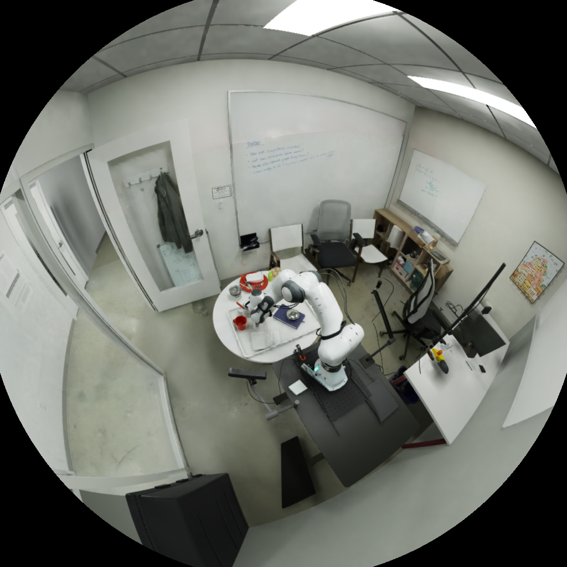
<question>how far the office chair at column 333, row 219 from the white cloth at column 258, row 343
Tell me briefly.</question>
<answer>Close to 1.87 m.</answer>
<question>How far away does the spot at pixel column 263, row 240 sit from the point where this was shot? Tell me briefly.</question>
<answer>It's 2.53 m away.</answer>
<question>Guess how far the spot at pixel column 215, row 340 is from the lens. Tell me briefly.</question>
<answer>It's roughly 2.21 m from the lens.</answer>
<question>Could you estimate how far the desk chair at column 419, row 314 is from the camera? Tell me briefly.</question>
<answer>It's roughly 1.74 m from the lens.</answer>
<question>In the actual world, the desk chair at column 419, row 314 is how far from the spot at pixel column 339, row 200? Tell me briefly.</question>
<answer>Around 1.66 m.</answer>
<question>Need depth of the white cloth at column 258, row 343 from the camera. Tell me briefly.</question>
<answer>Around 1.41 m.</answer>
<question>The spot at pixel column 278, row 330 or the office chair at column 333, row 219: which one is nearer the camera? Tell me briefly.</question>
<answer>The spot at pixel column 278, row 330 is closer.</answer>
